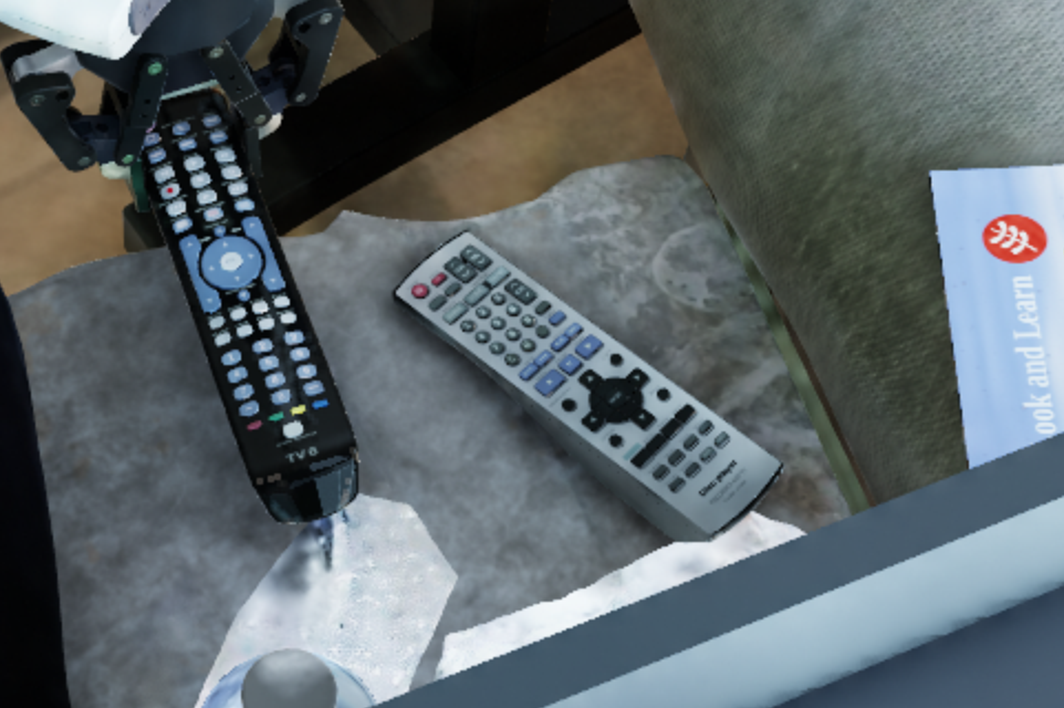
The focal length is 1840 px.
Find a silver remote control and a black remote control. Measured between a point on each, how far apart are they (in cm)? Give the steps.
Silver remote control: pixel (666, 434), depth ≈ 79.9 cm
Black remote control: pixel (313, 472), depth ≈ 76.1 cm
Gap in the image plane ≈ 15.2 cm
Depth gap = 79.9 − 76.1 = 3.8 cm
Distance = √(gap in the image plane² + depth gap²) = √(15.2² + 3.8²) = 15.7 cm
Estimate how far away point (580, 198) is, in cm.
88.4
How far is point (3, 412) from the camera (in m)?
0.678
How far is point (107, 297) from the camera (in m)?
0.843
